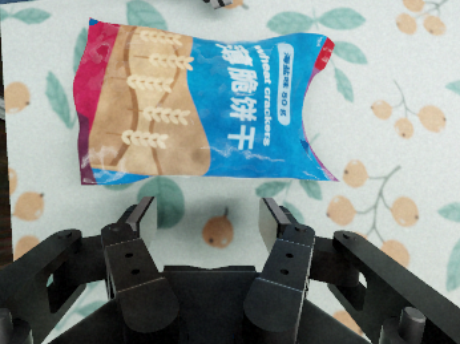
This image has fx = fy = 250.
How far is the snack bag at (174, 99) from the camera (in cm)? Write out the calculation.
Physical size ≈ 15.2 cm
Opposite edges: (74, 101), (304, 98)
Size in the image = sqrt((304 - 74)^2 + (101 - 98)^2) = 230 px
Distance from the camera = focal length * physical size / size in the image = 250 * 15.2 / 230 = 16.5 cm
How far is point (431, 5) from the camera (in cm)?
21.4
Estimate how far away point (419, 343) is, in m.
0.065
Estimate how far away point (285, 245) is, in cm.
8.8
